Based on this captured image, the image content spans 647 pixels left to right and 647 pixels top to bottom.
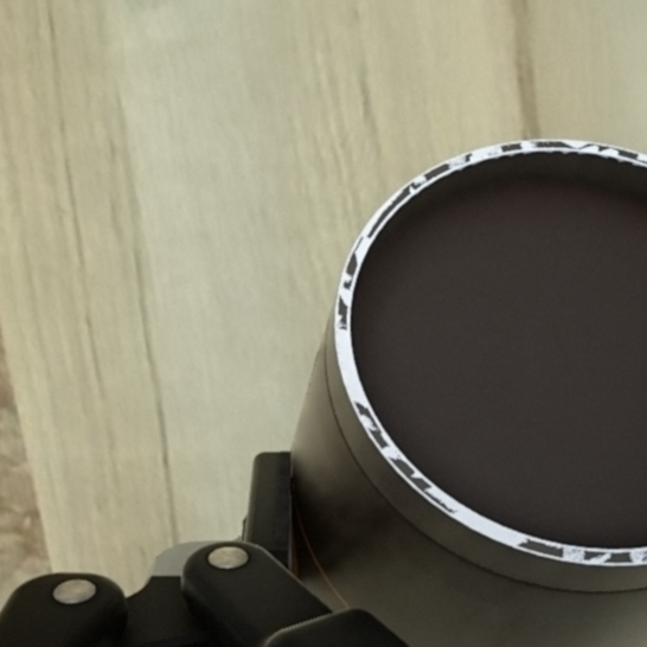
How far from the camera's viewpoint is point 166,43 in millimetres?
249

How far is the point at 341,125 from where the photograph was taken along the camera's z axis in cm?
25.2

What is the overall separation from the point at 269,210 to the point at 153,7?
57mm

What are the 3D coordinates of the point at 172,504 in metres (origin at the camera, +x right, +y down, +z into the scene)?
(-0.042, 0.050, 0.262)

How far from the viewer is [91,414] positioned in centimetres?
25.9

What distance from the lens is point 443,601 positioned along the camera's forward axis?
11.7cm

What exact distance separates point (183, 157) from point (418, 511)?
0.165m

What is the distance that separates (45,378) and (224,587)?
0.529ft

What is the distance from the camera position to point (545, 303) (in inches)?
4.96

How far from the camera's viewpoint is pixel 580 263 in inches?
5.10

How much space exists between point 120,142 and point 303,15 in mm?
56

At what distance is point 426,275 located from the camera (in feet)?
0.419

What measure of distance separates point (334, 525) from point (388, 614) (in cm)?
1.5

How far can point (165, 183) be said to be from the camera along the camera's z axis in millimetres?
252

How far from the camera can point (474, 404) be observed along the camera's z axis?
118 mm

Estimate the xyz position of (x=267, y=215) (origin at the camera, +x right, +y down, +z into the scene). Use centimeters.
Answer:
(-1.5, -2.8, 25.4)

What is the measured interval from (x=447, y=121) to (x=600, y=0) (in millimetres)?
46

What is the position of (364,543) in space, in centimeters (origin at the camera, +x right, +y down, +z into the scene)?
(0.5, 2.9, 12.2)
